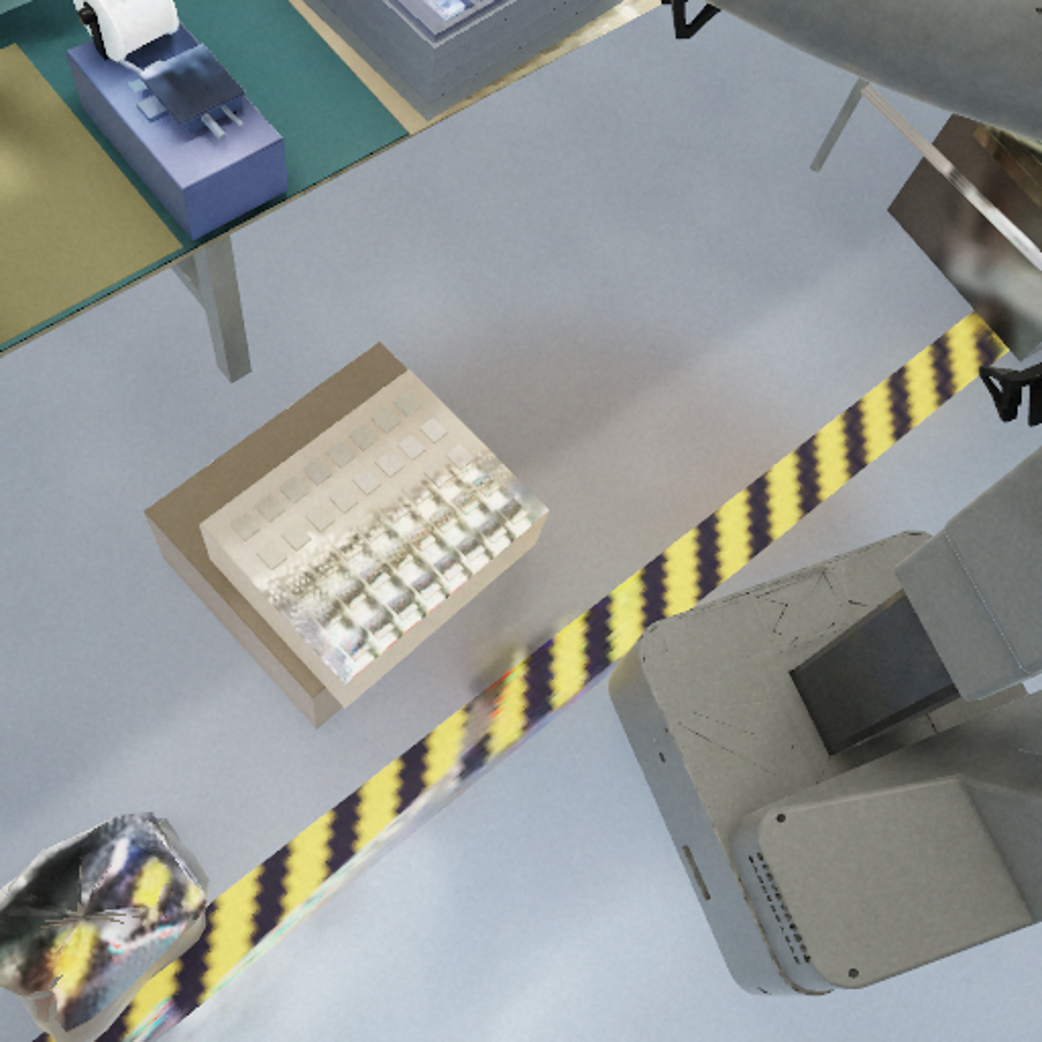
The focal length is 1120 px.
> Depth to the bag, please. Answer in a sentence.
The camera is 4 ft from the bag.
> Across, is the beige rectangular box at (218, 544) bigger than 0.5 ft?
Yes.
